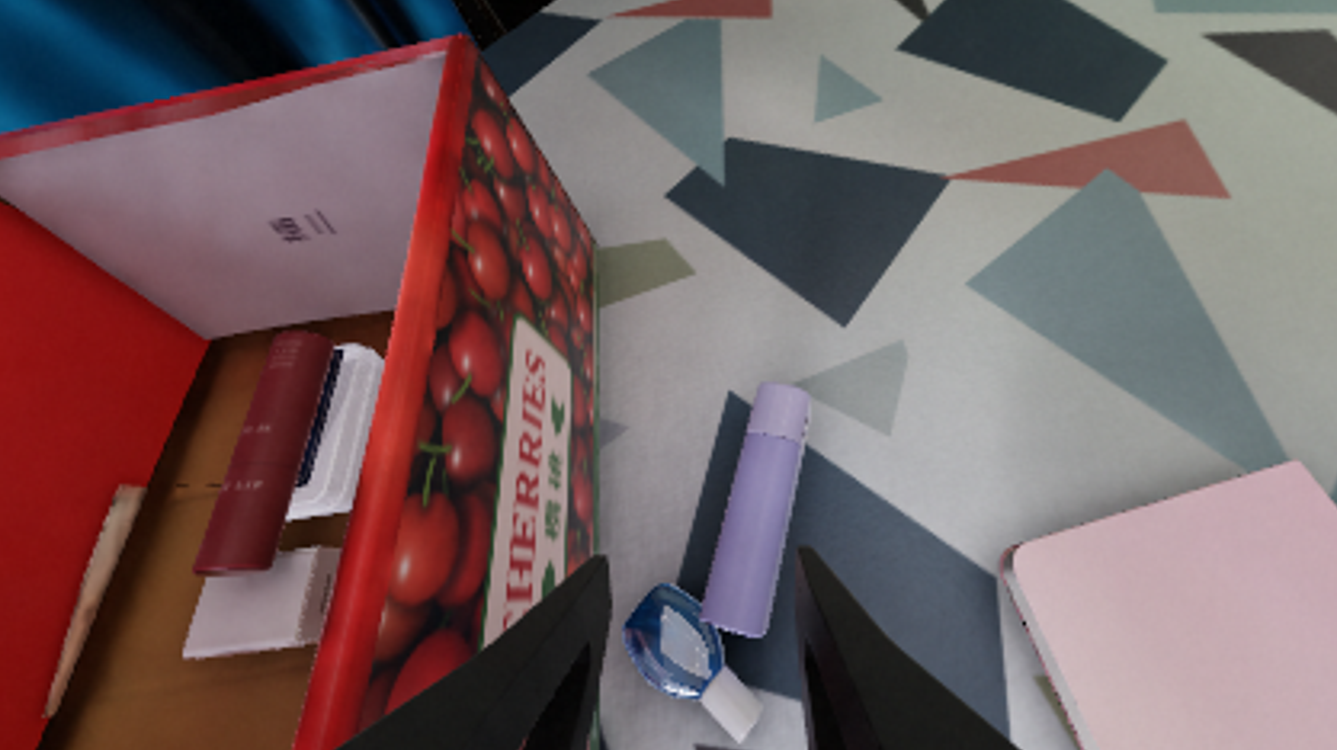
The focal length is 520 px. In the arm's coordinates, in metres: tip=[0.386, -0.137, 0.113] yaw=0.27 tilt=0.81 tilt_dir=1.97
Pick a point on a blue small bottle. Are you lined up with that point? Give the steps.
Blue small bottle: at (668, 623)
Going straight down, the gripper lands at: (745, 586)
Gap right in the image ≈ -0.030 m
Gap up in the image ≈ -0.011 m
Image right, in the arm's axes = (cos(yaw), sin(yaw)) = (cos(0.27), sin(0.27)) = (0.964, 0.267)
Image up, in the arm's axes = (-sin(yaw), cos(yaw)) = (-0.267, 0.964)
Move = gap right × image right + gap up × image up = -0.030 × (0.964, 0.267) + (-0.011) × (-0.267, 0.964) = (-0.026, -0.019) m
Goal = tip + move = (0.386, -0.137) + (-0.026, -0.019) = (0.360, -0.156) m
Length of the move = √((-0.026)² + (-0.019)²) = 0.032 m
Lined up (within 0.02 m)? 0.032 ≥ 0.02, so no
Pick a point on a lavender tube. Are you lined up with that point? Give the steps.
Lavender tube: at (767, 488)
Going straight down, the gripper lands at: (745, 586)
Gap right in the image ≈ 0.007 m
Gap up in the image ≈ 0.030 m
Image right, in the arm's axes = (cos(yaw), sin(yaw)) = (cos(0.27), sin(0.27)) = (0.964, 0.267)
Image up, in the arm's axes = (-sin(yaw), cos(yaw)) = (-0.267, 0.964)
Move = gap right × image right + gap up × image up = 0.007 × (0.964, 0.267) + 0.030 × (-0.267, 0.964) = (-0.001, 0.031) m
Goal = tip + move = (0.386, -0.137) + (-0.001, 0.031) = (0.385, -0.106) m
Length of the move = √((-0.001)² + 0.031²) = 0.031 m
Lined up (within 0.02 m)? 0.031 ≥ 0.02, so no
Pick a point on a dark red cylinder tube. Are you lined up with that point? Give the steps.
Dark red cylinder tube: at (296, 366)
Going straight down, the gripper lands at: (745, 586)
Gap right in the image ≈ -0.190 m
Gap up in the image ≈ 0.084 m
Image right, in the arm's axes = (cos(yaw), sin(yaw)) = (cos(0.27), sin(0.27)) = (0.964, 0.267)
Image up, in the arm's axes = (-sin(yaw), cos(yaw)) = (-0.267, 0.964)
Move = gap right × image right + gap up × image up = -0.190 × (0.964, 0.267) + 0.084 × (-0.267, 0.964) = (-0.206, 0.030) m
Goal = tip + move = (0.386, -0.137) + (-0.206, 0.030) = (0.180, -0.107) m
Length of the move = √((-0.206)² + 0.030²) = 0.208 m
Lined up (within 0.02 m)? 0.208 ≥ 0.02, so no
